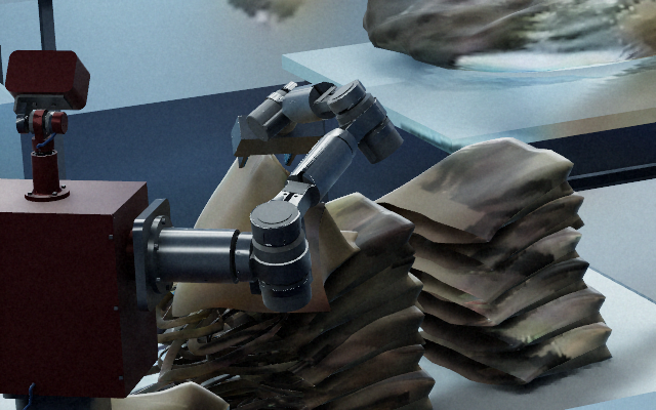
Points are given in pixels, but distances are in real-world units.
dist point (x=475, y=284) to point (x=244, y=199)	0.48 m
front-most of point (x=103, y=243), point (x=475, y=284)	point (x=103, y=243)
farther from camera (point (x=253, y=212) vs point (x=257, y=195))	point (x=257, y=195)
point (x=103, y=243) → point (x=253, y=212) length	0.23 m
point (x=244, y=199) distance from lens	4.31 m
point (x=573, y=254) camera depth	4.59 m
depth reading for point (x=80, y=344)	3.69 m
